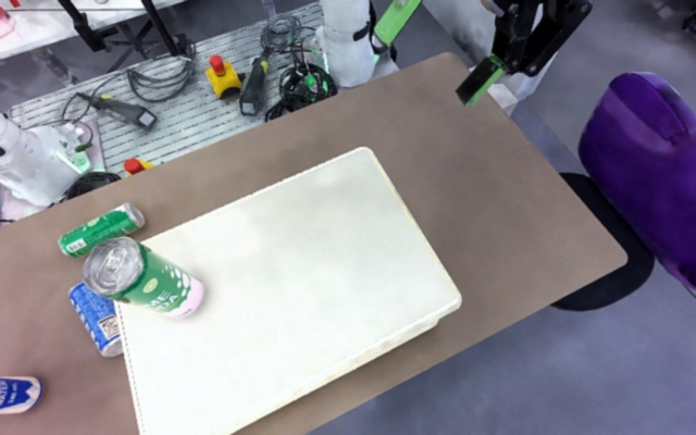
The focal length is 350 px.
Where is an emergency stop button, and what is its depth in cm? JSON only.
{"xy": [226, 75], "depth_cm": 94.4}
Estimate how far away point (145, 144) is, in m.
0.93
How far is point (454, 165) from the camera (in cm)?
71.7
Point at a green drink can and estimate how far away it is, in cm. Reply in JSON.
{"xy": [81, 236], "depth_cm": 63.4}
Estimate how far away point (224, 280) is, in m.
0.42
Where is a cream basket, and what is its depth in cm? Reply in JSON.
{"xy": [289, 330], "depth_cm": 39.5}
